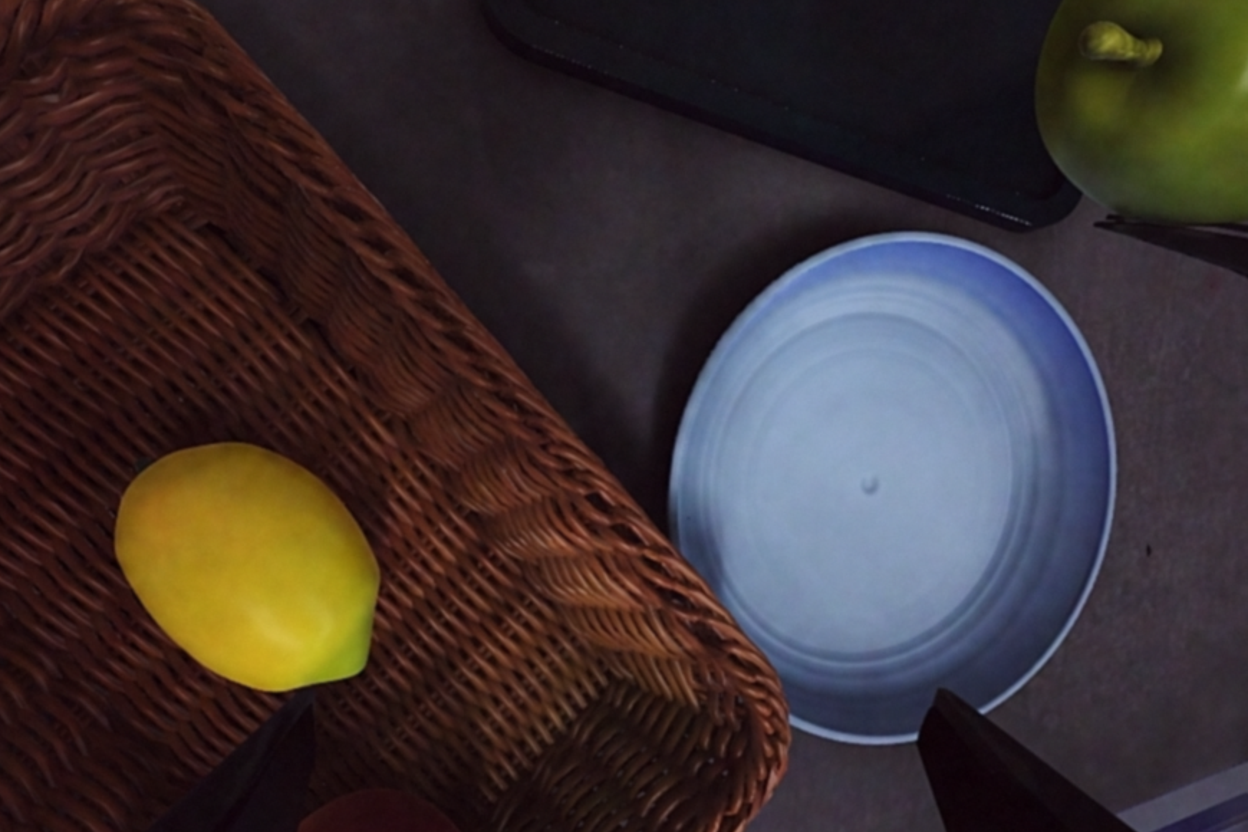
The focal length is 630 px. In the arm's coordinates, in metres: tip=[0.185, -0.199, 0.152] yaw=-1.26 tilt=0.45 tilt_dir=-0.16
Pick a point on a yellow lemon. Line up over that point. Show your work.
Yellow lemon: pixel (223, 589)
Spot straight below the gripper: (515, 535)
Error right in the picture ≈ -0.077 m
Error up in the picture ≈ -0.001 m
Picture right, in the arm's axes = (cos(yaw), sin(yaw)) = (cos(-1.26), sin(-1.26)) = (0.306, -0.952)
Picture up, in the arm's axes = (-sin(yaw), cos(yaw)) = (0.952, 0.306)
Move = error right × picture right + error up × picture up = -0.077 × (0.306, -0.952) + (-0.001) × (0.952, 0.306) = (-0.025, 0.073) m
Goal = tip + move = (0.185, -0.199) + (-0.025, 0.073) = (0.160, -0.126) m
Distance to move = √((-0.025)² + 0.073²) = 0.077 m
Lined up before moving (within 0.02 m)? 0.077 ≥ 0.02, so no
